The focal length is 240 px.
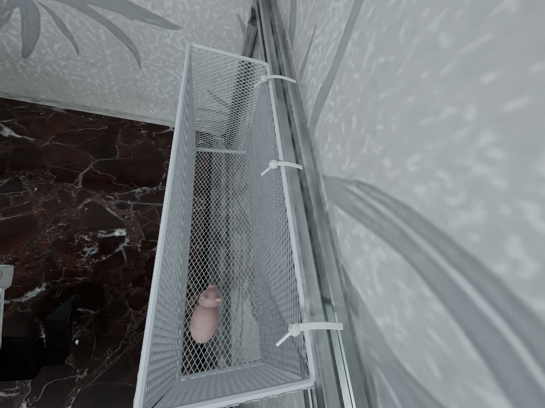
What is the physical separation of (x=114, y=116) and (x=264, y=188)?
603 millimetres

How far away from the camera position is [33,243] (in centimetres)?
43.9

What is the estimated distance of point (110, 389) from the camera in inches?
14.87

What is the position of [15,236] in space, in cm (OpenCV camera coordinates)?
(-47.3, 5.9, 43.6)

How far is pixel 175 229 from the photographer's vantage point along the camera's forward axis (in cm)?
21.4

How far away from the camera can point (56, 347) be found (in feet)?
0.991

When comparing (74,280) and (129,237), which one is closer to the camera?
(74,280)

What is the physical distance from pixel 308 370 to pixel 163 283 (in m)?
0.116

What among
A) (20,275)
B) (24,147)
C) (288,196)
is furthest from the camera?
(24,147)

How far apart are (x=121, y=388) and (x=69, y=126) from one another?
580 millimetres

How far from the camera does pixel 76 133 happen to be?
0.572 m

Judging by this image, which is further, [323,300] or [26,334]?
[26,334]

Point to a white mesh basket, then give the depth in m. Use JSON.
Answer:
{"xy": [177, 204], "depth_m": 0.223}

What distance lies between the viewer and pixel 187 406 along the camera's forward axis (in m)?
0.121

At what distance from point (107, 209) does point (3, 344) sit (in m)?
0.295

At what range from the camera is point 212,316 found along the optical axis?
26.7cm

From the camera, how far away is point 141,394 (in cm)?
11.7

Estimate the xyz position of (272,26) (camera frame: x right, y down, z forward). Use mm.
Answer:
(0, -286, 381)
